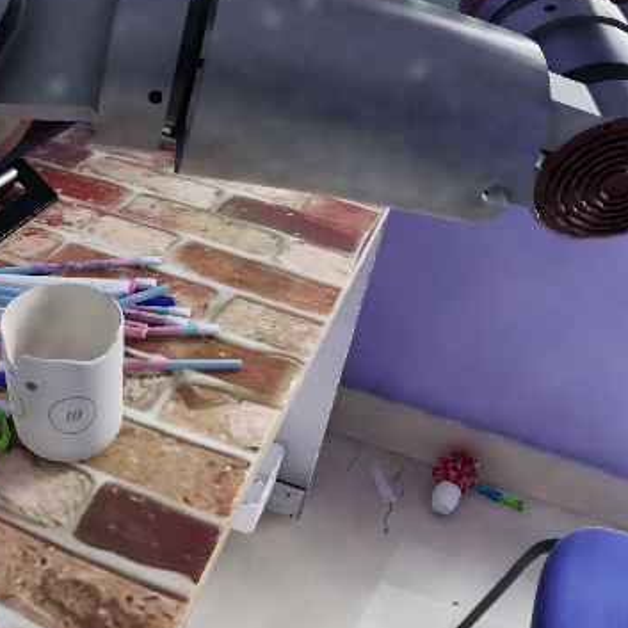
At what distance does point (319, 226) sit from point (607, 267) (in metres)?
0.69

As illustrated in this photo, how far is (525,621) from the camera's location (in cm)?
121.8

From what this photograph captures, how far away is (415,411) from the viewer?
1456 mm

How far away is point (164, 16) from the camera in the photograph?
17.1 centimetres

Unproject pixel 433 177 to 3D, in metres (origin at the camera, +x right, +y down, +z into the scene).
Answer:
(0.036, -0.042, 0.205)

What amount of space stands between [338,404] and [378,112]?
4.405 ft

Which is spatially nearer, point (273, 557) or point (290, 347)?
point (290, 347)

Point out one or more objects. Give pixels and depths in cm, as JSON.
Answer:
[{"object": "white cup", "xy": [64, 376], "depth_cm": 37.0}]

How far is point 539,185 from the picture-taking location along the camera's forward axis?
0.25 m

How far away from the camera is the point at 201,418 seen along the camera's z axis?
1.541ft

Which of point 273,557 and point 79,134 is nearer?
point 79,134

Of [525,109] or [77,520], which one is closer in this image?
[525,109]

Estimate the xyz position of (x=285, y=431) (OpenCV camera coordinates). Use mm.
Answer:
(-52, 209, 1207)

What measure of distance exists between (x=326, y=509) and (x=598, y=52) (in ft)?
4.08

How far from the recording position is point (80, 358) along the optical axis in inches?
17.90

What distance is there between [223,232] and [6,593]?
0.42 metres

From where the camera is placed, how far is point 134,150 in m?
0.20

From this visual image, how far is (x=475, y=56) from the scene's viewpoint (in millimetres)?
194
